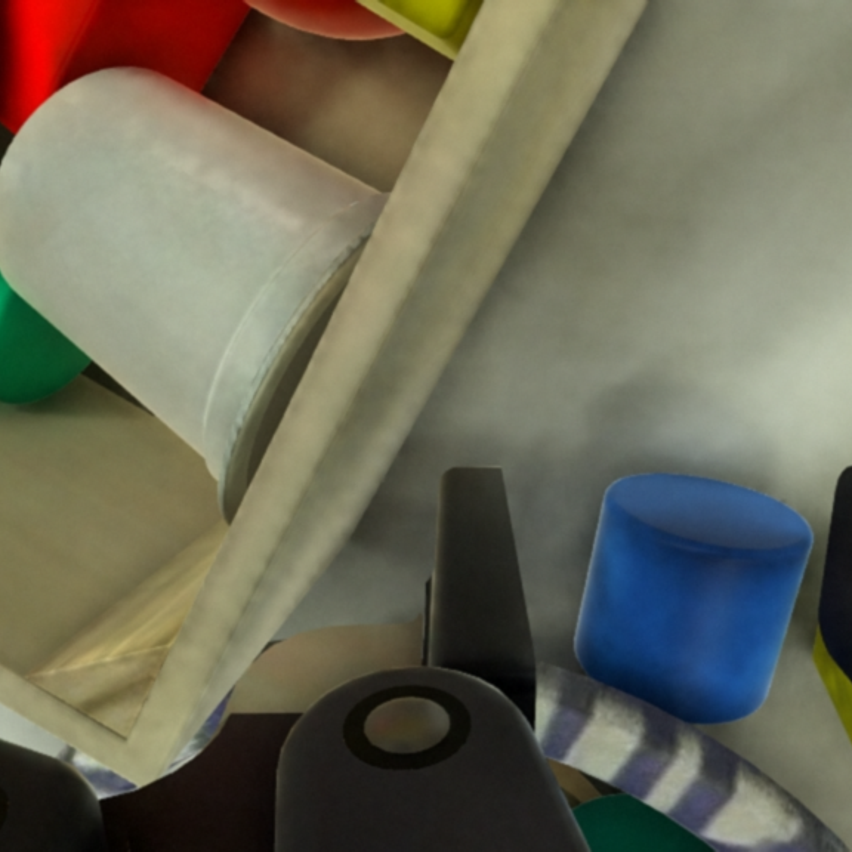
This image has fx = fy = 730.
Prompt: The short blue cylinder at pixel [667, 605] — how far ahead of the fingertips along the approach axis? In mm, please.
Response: Still 12 mm.

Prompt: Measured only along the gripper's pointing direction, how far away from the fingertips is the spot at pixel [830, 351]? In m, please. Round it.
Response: 0.03 m from the fingertips.

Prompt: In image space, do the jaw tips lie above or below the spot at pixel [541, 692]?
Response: In the picture, the jaw tips are above the spot at pixel [541, 692].

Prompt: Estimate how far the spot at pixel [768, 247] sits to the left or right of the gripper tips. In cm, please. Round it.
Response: From here, 2 cm right.

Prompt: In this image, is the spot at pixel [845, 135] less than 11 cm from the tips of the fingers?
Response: Yes.

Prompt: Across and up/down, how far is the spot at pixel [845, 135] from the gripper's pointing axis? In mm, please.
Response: Move the gripper 31 mm right and 47 mm up.

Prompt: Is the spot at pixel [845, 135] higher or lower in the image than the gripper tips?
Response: The spot at pixel [845, 135] is higher in the image.

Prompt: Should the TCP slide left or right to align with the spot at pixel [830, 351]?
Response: Easy: right.

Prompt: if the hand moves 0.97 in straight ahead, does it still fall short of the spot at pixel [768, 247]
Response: Yes.

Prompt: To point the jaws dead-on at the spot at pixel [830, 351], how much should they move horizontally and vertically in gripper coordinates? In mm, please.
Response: To center the spot at pixel [830, 351] on the tool axis, the gripper moves 33 mm right and 17 mm up.

